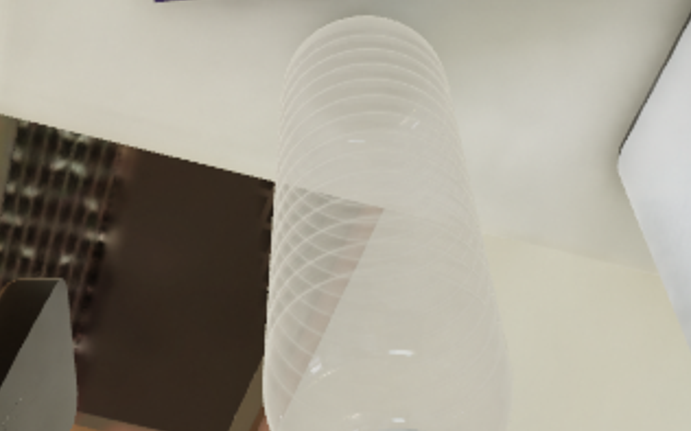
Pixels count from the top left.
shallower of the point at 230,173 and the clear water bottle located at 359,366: The clear water bottle located at 359,366.
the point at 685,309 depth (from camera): 29.7 cm.
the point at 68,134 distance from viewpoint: 110.3 cm.
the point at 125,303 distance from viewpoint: 127.8 cm.
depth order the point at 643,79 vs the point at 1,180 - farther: The point at 1,180.
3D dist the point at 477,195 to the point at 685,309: 10.7 cm.
